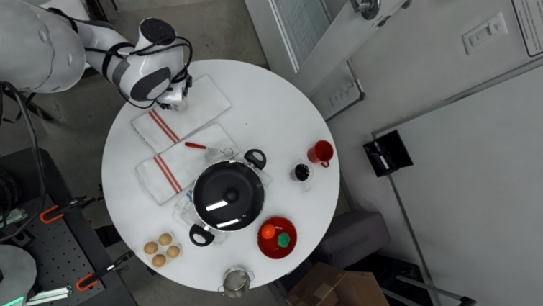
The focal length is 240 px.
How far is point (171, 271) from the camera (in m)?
0.836
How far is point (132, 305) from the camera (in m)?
0.701
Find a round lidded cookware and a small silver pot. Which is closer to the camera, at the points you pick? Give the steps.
Round lidded cookware: pixel (234, 199), depth ~ 77.1 cm
Small silver pot: pixel (238, 287), depth ~ 90.0 cm
Comparison: 77.1 < 90.0
Answer: round lidded cookware
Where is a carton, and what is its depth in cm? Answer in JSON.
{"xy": [340, 300], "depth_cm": 123.8}
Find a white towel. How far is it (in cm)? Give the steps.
Position in the image: (173, 166)
Opposite edges: (143, 189), (226, 133)
Size in the image = sqrt((226 - 143)**2 + (189 - 133)**2) = 100 px
Actual size ~ 35.0 cm
Distance from the camera = focal length * actual size / size in the image = 240 * 35.0 / 100 = 84.0 cm
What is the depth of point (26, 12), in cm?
28.3
